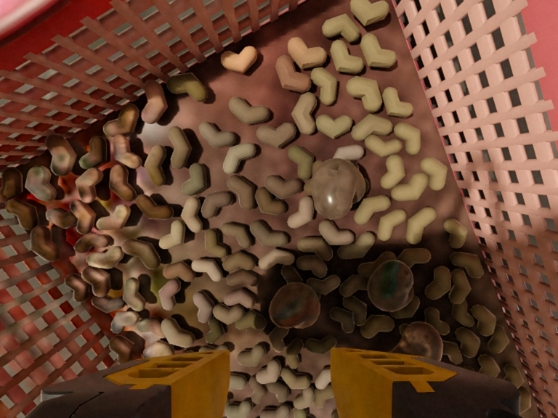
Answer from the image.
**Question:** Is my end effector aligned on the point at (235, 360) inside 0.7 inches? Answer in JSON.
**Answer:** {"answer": false}

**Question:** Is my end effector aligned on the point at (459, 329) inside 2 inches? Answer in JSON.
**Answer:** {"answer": false}

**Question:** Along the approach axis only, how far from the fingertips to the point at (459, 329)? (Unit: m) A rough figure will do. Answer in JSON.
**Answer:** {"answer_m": 0.05}

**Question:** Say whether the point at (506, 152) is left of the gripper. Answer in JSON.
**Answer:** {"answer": false}

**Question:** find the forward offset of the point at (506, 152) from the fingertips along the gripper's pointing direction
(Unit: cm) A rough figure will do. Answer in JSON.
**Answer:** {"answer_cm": 4}

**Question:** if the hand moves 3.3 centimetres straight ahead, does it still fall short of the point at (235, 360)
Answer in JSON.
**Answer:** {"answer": true}

